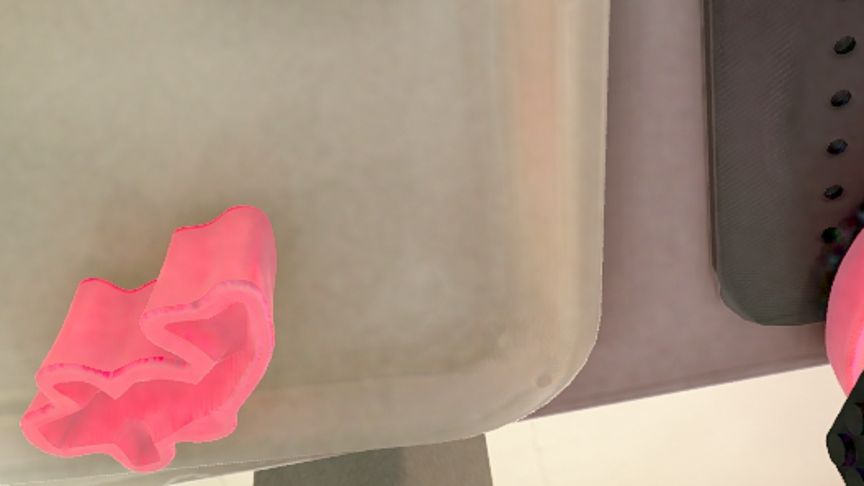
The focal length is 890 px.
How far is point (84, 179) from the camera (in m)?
0.199
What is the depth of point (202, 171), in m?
0.198
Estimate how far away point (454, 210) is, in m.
0.204
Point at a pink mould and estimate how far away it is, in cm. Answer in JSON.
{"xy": [174, 328], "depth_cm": 19.1}
